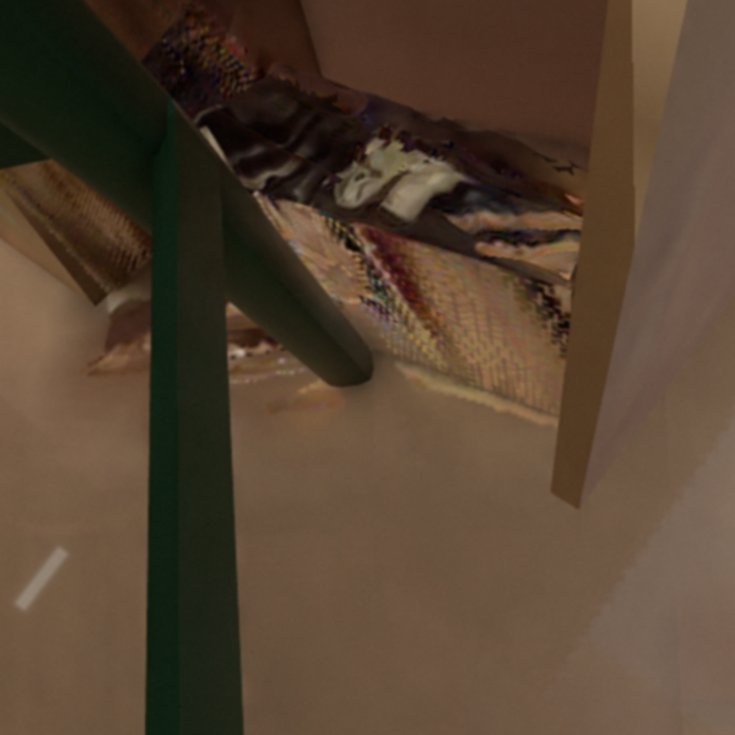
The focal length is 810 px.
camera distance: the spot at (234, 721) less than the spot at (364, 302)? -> yep
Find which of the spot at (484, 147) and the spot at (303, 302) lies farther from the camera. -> the spot at (484, 147)
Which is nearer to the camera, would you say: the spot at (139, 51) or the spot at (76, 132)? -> the spot at (76, 132)
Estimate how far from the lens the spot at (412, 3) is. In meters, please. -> 0.543 meters
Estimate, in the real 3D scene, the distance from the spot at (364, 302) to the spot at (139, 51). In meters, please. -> 0.219 meters
